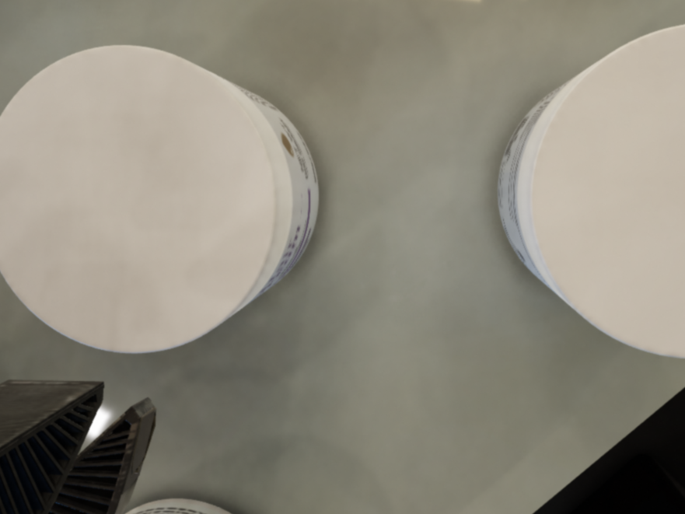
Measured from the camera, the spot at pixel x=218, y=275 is 211 millimetres away.
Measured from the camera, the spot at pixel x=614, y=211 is 193 millimetres away.
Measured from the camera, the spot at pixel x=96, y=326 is 218 millimetres away.
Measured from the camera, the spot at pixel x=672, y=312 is 194 millimetres away.
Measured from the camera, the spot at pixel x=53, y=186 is 214 millimetres away.
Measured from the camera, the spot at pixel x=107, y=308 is 217 millimetres away.
